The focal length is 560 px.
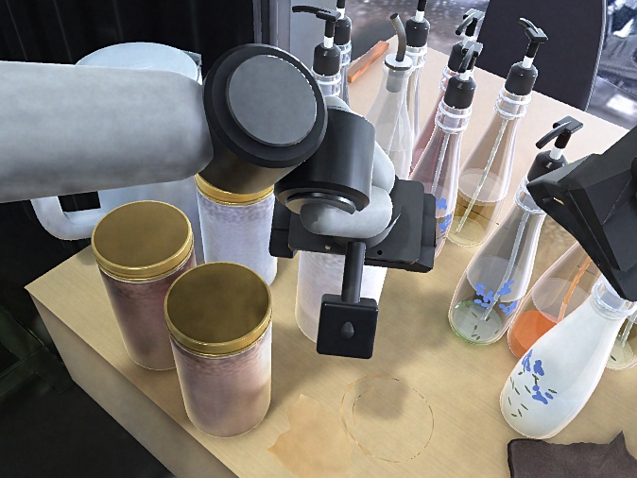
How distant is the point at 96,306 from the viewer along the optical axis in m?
0.66

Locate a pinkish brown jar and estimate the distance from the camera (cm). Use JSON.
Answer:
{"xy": [238, 379], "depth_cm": 47.8}

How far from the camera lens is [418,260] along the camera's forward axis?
44.1cm

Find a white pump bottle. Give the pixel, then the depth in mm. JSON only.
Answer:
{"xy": [569, 353], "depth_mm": 485}

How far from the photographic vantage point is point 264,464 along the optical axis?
54.2 centimetres

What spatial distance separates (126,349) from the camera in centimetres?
60.5

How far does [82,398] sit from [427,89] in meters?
1.31

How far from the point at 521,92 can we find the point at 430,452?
0.39m

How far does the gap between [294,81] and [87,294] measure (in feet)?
1.63

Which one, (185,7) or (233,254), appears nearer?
(233,254)

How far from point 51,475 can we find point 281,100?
5.110 ft

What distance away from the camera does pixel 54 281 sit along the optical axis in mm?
679

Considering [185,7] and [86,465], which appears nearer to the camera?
[185,7]

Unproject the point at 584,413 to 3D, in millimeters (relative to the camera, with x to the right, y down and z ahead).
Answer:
(291, 191, 605)

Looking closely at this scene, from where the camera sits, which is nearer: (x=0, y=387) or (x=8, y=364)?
(x=0, y=387)

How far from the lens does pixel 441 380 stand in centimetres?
62.1

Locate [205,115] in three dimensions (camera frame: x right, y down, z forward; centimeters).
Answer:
(-5.3, -5.7, 26.0)

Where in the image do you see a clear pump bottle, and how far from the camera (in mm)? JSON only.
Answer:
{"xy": [473, 319], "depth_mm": 619}

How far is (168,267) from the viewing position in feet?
1.63

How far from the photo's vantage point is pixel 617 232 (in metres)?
0.22
